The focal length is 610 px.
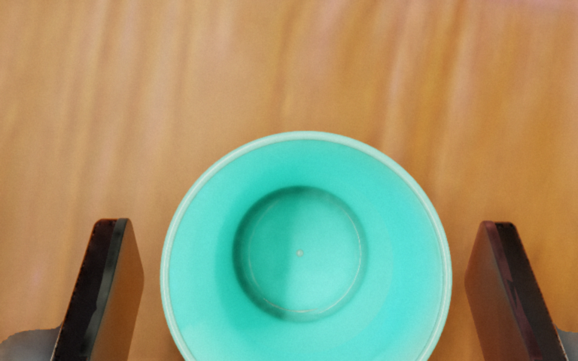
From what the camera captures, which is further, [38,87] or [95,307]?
[38,87]

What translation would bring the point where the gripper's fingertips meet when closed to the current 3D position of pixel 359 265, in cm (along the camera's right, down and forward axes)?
(1.6, 1.5, 2.6)

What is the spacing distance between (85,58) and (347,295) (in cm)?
10.0

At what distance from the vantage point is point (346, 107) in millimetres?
172

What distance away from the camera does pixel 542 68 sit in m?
0.173

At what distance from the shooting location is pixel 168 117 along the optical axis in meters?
0.172

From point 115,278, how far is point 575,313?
125 mm

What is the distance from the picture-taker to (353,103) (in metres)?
0.172

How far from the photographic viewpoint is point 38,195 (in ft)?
0.561

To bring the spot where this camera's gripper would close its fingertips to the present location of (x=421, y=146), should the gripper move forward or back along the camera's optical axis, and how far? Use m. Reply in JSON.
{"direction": "forward", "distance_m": 0.030}

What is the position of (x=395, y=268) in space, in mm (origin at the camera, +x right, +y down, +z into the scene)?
(24, 20, 135)

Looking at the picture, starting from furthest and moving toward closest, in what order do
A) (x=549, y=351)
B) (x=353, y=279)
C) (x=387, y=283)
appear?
(x=353, y=279) > (x=387, y=283) > (x=549, y=351)

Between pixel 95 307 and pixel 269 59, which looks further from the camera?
pixel 269 59

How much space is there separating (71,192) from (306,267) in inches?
2.72

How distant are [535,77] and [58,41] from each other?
0.446 ft

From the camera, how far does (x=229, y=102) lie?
0.566 ft

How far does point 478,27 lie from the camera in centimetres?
17.4

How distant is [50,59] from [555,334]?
0.146 meters

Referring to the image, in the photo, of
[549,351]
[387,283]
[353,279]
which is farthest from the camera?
[353,279]

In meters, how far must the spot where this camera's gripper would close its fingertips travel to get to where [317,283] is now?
0.032

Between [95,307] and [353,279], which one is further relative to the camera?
[353,279]

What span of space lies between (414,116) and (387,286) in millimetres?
56

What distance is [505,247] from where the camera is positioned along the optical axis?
0.121m

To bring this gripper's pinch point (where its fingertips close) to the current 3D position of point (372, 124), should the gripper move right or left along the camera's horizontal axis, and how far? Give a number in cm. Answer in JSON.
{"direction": "right", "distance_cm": 2.0}

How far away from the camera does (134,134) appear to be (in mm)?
172

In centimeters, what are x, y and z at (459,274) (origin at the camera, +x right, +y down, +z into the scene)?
(4.7, 2.6, 16.9)

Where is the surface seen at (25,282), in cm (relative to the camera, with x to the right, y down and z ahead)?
(-7.3, 2.8, 17.0)
